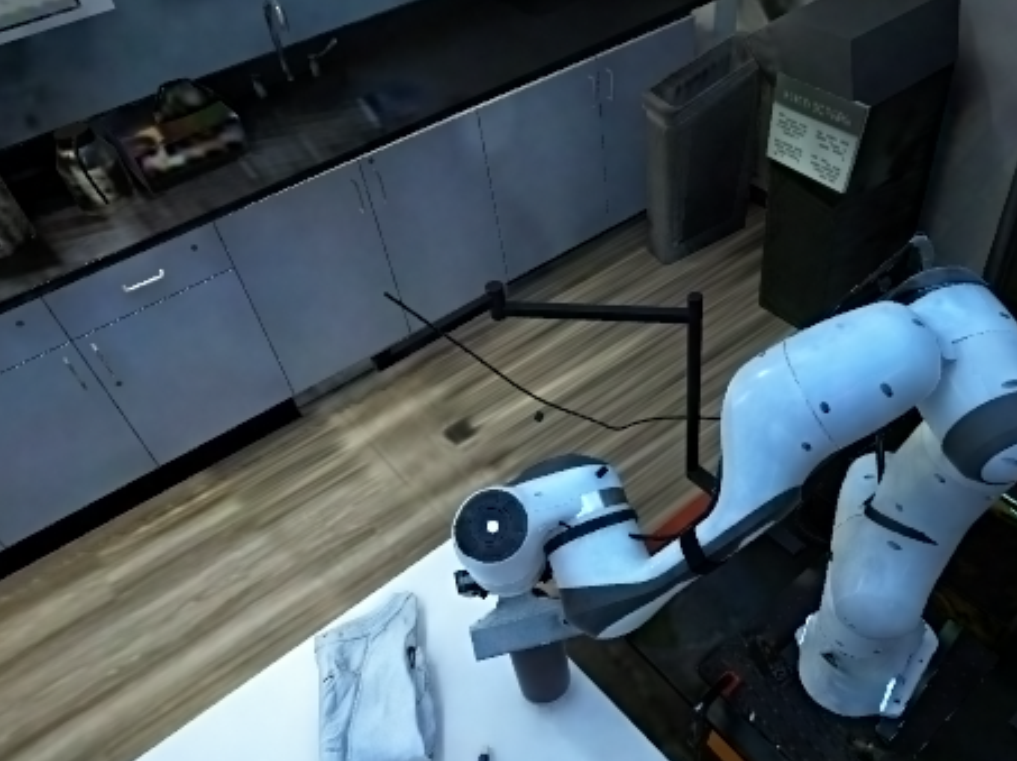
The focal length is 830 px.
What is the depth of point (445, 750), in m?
1.309
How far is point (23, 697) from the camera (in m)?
2.235
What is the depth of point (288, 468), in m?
2.731
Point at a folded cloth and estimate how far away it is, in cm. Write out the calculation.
Position in the image: (355, 676)
Edges: (318, 690), (430, 677)
Size in pixels = √((430 - 318)² + (690 - 677)²) = 113 px
Real size ≈ 17.3 cm
Distance from the camera = focal length × real size / size in pixels = 830 × 17.3 / 113 = 127.1 cm
